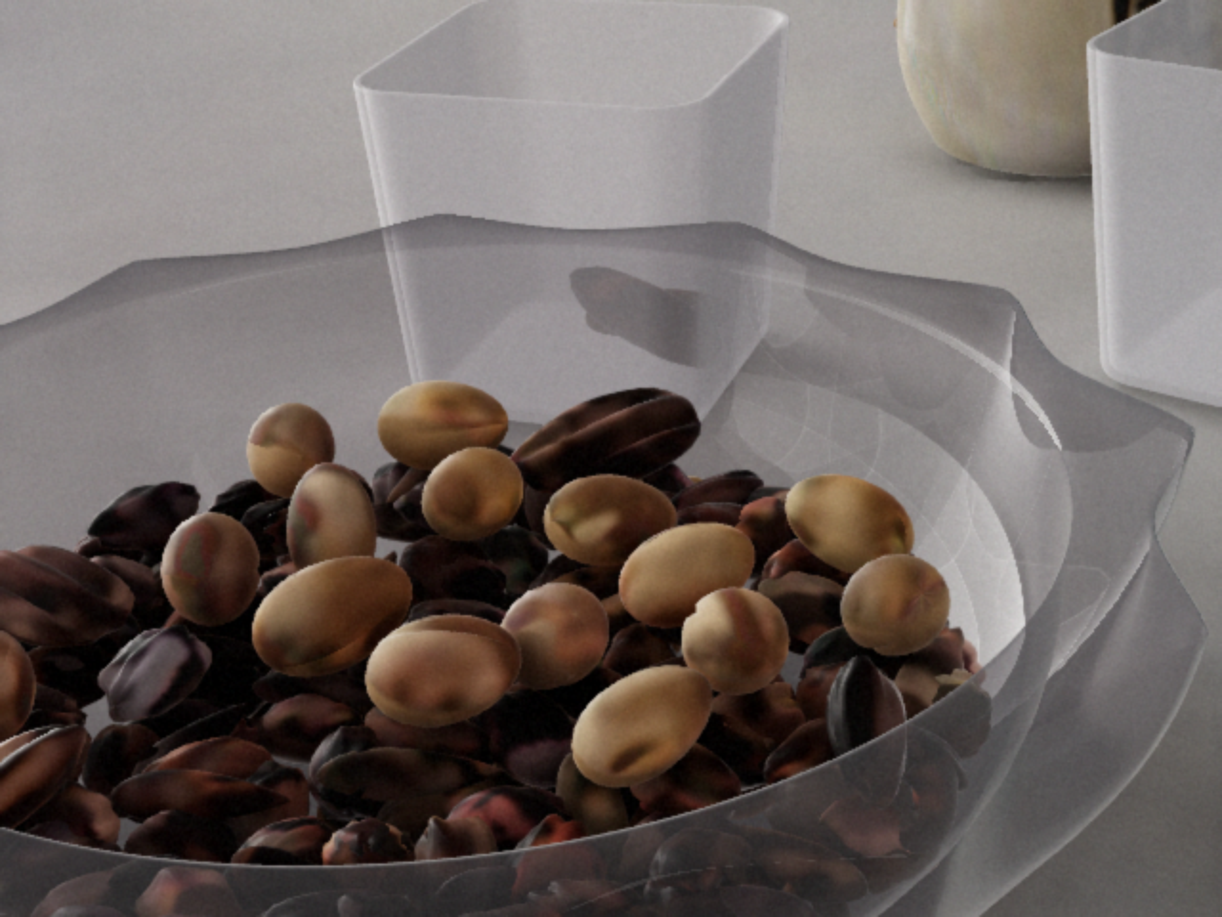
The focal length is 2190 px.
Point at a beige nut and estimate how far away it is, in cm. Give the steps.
Position in the image: (860, 514)
Edges: (798, 538), (898, 500)
Apparent span = √((898 − 798)² + (538 − 500)²) = 107 px
Actual span ≈ 1.4 cm
Distance from the camera = focal length × actual span ÷ apparent span = 2190 × 1.4 ÷ 107 = 28.7 cm
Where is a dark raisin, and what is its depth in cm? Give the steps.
Position in the image: (146, 692)
Edges: (124, 647), (179, 703)
Apparent span = √((179 − 124)² + (703 − 647)²) = 78 px
Actual span ≈ 1.0 cm
Distance from the camera = focal length × actual span ÷ apparent span = 2190 × 1.0 ÷ 78 = 28.1 cm
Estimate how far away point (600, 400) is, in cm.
31.9
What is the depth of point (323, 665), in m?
0.271
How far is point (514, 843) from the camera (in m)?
0.247
